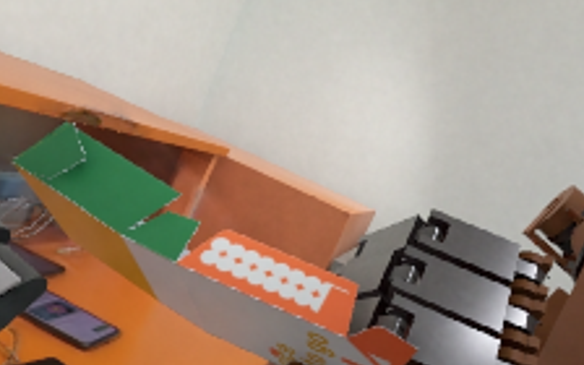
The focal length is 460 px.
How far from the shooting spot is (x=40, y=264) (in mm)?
884

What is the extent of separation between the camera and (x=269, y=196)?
3.578ft

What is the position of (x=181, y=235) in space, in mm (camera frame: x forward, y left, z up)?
(295, 63, -36)

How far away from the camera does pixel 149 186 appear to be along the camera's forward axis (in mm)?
325

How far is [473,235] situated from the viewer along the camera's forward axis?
0.281m

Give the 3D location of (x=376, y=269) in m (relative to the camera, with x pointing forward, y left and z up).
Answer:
(0.285, -0.058, -0.058)

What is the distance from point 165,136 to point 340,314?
2.148 feet

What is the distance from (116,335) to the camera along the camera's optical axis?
74.0 cm

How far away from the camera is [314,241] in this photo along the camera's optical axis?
1.052 m

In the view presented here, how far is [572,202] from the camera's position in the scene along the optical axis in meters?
0.664

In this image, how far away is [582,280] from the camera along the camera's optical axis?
46.0 centimetres

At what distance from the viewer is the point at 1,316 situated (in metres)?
0.231

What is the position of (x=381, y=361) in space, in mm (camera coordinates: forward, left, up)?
(245, -53, -103)

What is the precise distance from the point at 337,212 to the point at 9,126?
0.691 m
